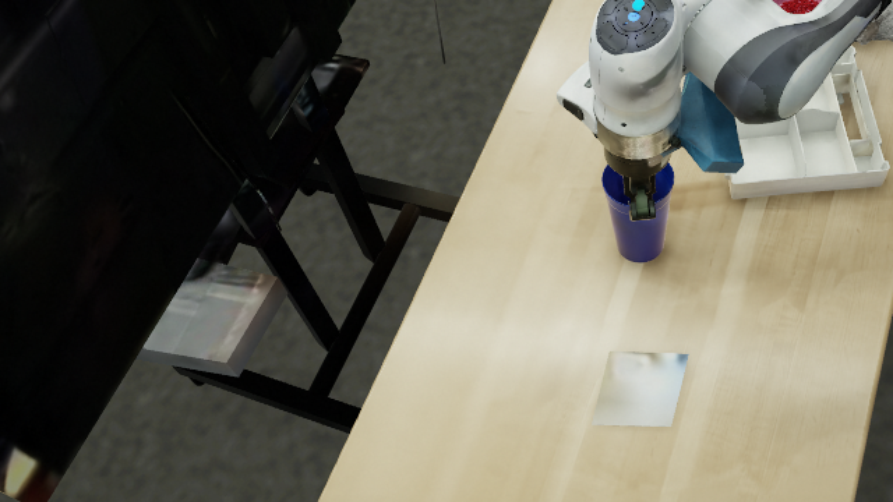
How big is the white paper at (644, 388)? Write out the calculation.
Actual size ≈ 9.7 cm
Edges: (600, 387), (679, 390)
Size in pixels = sqrt((679 - 600)^2 + (390 - 387)^2) = 79 px
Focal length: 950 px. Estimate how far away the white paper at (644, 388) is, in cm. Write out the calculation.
Distance from the camera = focal length * actual size / size in pixels = 950 * 9.7 / 79 = 116.6 cm
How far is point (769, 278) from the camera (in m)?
1.241
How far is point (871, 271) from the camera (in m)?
1.219
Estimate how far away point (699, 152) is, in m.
0.967
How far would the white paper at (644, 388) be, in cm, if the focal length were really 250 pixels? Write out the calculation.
Distance from the camera = focal length * actual size / size in pixels = 250 * 9.7 / 79 = 30.7 cm
